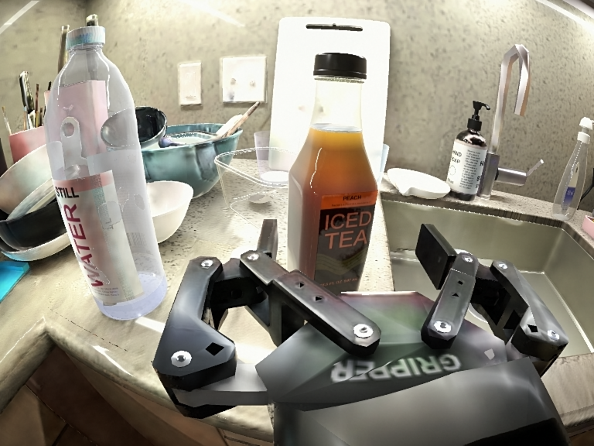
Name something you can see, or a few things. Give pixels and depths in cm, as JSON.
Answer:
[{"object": "clear plastic bottle", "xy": [95, 200], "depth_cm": 16.7}, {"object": "soap bottle", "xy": [464, 159], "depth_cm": 49.3}, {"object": "iced tea bottle", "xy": [322, 173], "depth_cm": 19.3}]

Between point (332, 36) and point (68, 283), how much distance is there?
0.657 m

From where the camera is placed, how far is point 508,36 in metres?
0.434

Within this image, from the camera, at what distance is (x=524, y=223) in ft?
1.654

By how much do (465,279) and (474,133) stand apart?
52.3 cm

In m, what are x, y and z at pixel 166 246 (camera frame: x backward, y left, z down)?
(-0.340, 0.170, 0.031)

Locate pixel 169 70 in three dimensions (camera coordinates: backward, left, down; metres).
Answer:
(-0.639, 0.347, -0.415)

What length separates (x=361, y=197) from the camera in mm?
204

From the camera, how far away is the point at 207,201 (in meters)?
0.469

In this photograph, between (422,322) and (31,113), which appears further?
(31,113)

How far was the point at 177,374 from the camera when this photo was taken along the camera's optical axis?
0.061m

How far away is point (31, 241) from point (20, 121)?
0.579m

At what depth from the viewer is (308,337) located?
8.1 cm

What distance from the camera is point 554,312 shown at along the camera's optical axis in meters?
0.413

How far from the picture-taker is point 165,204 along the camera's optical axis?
0.386m

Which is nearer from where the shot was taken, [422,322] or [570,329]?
[422,322]

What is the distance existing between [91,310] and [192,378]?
0.249m
